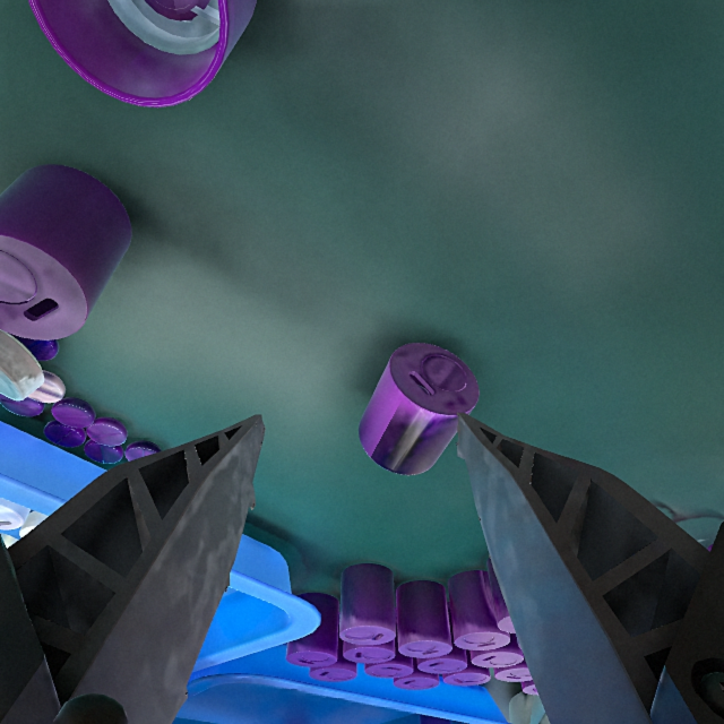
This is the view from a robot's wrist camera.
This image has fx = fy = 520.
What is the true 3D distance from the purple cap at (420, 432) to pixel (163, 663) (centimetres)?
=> 8.9 cm
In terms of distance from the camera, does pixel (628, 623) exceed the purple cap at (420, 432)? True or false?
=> false
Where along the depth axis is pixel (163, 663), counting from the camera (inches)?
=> 2.6 in
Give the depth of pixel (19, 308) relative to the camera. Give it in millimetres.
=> 111 mm
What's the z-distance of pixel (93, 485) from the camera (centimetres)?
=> 7.7 cm
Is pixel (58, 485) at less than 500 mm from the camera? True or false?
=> true
